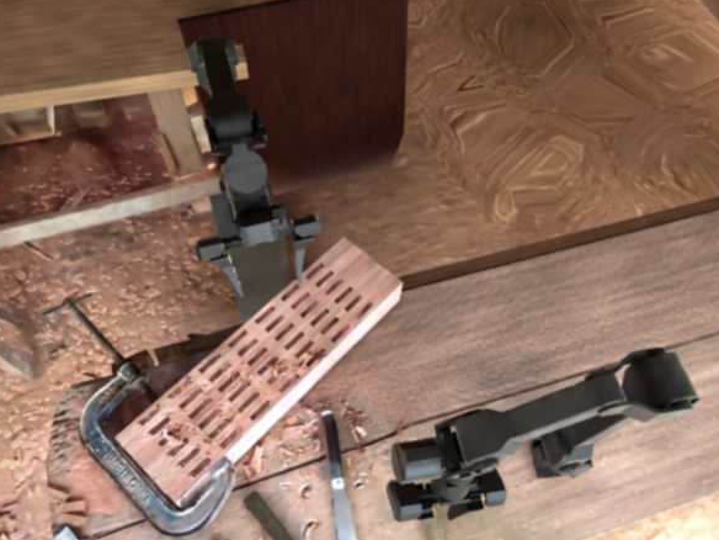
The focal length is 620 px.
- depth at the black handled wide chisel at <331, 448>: 1.09 m.
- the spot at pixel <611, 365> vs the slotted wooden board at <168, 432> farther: The spot at pixel <611, 365>.
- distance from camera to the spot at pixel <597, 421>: 0.89 m.
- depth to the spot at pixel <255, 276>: 1.47 m.
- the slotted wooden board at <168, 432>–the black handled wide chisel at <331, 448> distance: 0.28 m.
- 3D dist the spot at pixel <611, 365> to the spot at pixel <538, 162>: 1.31 m.
